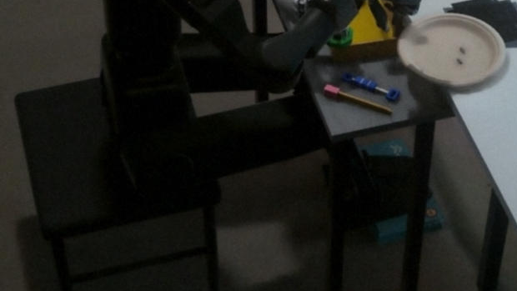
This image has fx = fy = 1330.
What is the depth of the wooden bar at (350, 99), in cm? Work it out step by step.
Real size ~ 14.9 cm
Edge pixels: (323, 89), (391, 114)
Apparent size = sqrt((391 - 323)**2 + (114 - 89)**2) = 72 px
Depth = focal length * real size / apparent size = 1330 * 14.9 / 72 = 275.2 cm
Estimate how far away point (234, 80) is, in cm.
309.4
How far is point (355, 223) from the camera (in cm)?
328.9
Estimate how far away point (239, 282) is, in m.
3.25
